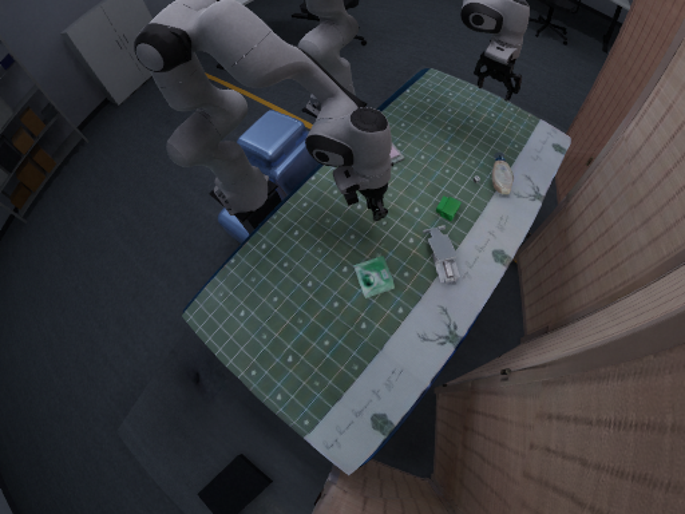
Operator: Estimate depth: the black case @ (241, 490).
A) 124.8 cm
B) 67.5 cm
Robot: A) 124.8 cm
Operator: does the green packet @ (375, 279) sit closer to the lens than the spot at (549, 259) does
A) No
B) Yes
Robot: B) Yes
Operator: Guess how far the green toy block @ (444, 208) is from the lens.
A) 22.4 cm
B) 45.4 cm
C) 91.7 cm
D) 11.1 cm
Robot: C) 91.7 cm
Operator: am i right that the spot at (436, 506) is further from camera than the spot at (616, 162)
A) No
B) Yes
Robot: B) Yes
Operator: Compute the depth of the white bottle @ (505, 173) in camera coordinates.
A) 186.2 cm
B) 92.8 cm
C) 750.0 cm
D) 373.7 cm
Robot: B) 92.8 cm
